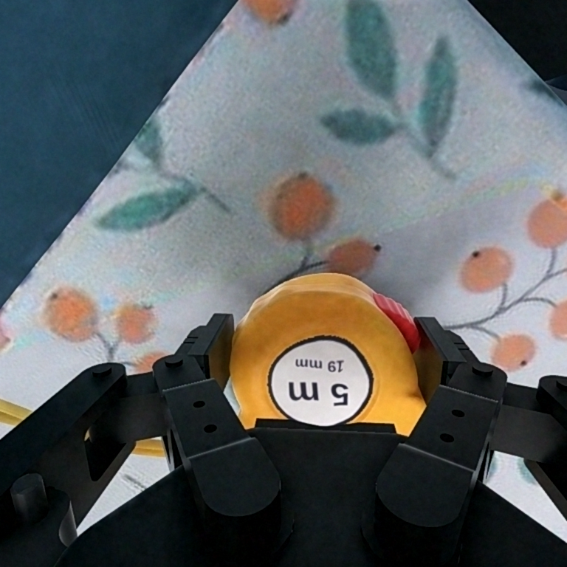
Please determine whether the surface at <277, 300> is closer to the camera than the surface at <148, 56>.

Yep

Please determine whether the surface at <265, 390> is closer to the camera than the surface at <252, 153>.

Yep

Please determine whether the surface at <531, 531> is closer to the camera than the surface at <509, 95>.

Yep

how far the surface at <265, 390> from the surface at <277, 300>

3.2 centimeters

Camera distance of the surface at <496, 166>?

16.2 centimeters

